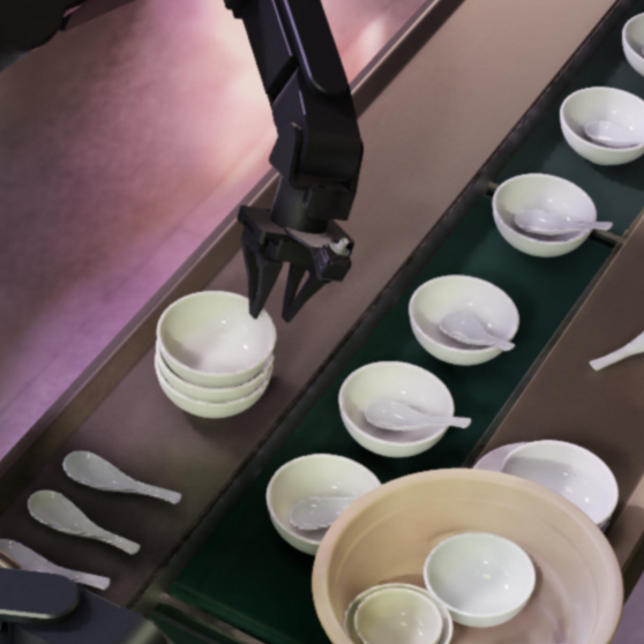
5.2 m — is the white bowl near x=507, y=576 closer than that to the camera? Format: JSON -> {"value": true}
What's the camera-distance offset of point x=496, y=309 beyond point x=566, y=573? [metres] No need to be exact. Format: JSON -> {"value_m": 0.3}
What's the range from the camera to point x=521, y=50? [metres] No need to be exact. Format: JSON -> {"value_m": 2.8}
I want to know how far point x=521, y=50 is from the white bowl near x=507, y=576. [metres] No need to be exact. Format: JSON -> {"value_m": 0.8}
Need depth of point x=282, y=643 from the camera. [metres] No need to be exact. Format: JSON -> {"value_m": 2.2}
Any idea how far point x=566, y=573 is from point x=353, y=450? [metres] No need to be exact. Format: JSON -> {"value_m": 0.3}
